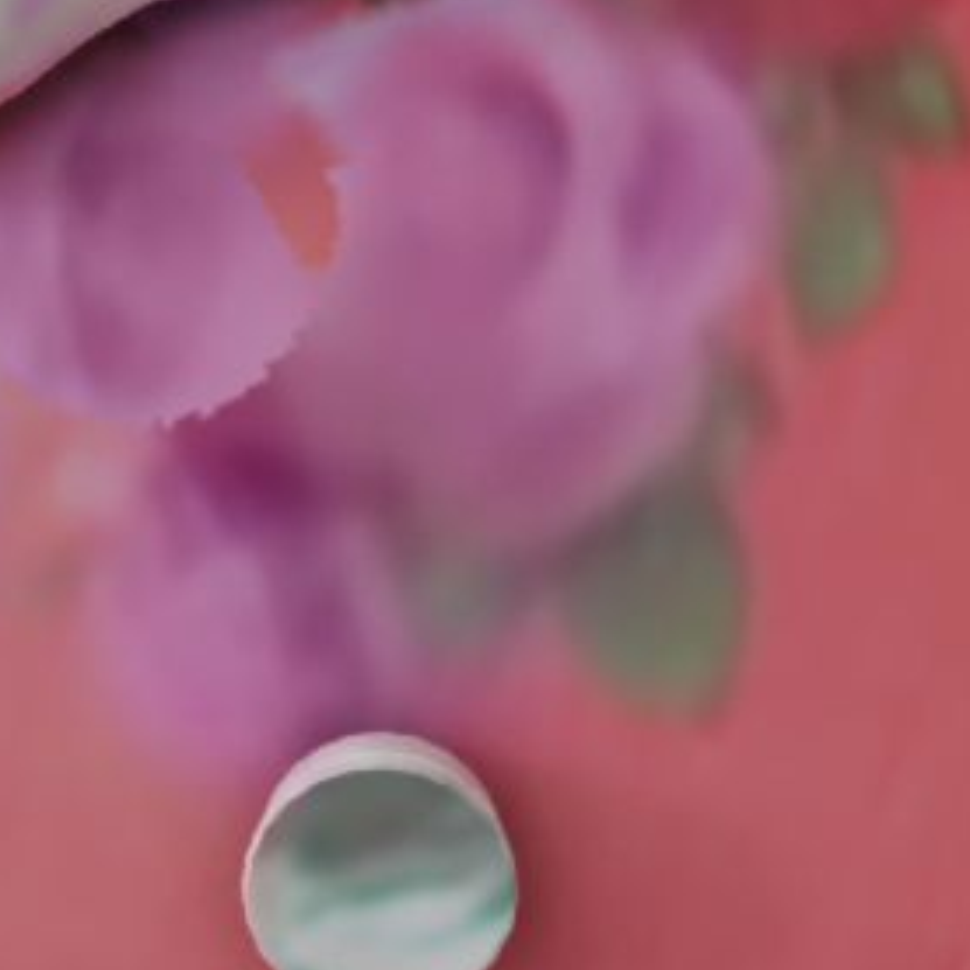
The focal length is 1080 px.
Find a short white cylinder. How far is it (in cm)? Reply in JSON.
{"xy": [400, 842], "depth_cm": 15.2}
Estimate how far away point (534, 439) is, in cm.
18.0
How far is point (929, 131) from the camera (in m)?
0.184
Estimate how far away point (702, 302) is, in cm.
18.1
